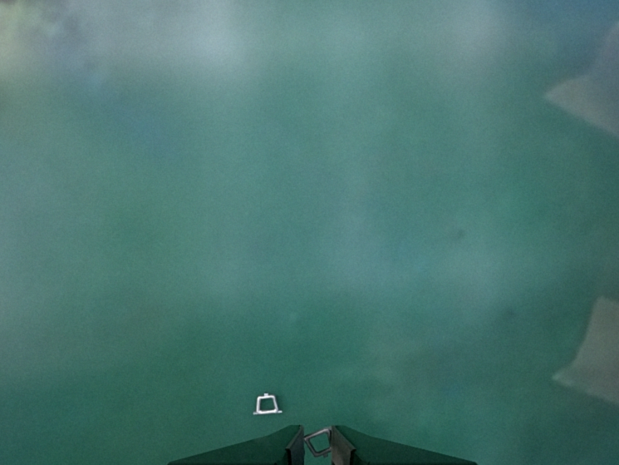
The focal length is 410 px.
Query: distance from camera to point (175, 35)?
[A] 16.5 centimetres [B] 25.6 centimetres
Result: A
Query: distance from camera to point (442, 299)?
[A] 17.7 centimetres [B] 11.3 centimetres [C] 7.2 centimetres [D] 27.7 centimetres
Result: A
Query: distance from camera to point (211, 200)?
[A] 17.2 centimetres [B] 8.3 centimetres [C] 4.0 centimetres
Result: A
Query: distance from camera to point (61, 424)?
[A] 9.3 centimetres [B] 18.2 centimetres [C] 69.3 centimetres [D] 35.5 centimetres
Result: B
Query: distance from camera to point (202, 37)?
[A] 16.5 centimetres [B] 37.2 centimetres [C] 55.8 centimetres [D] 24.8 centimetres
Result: A
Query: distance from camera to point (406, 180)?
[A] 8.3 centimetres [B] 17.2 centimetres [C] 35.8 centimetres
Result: B
